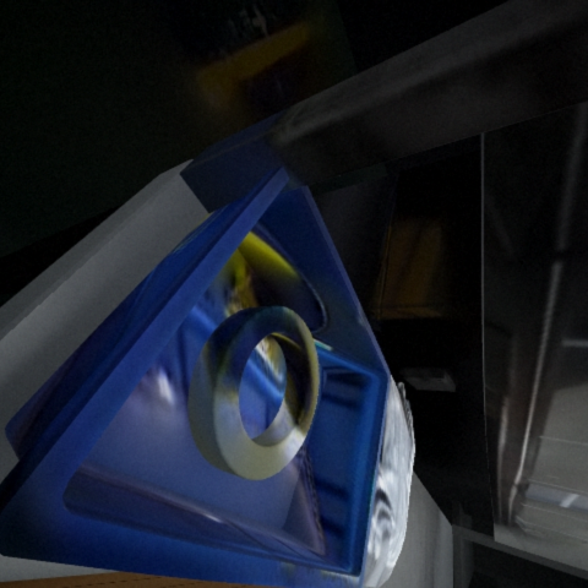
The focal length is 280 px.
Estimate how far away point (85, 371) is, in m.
0.10
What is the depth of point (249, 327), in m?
0.18
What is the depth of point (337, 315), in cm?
24.2
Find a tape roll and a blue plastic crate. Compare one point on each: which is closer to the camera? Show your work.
Tape roll: at (239, 458), depth ≈ 16.6 cm
Blue plastic crate: at (71, 504), depth ≈ 7.0 cm
Compare the depths: 7.0 < 16.6
Answer: blue plastic crate
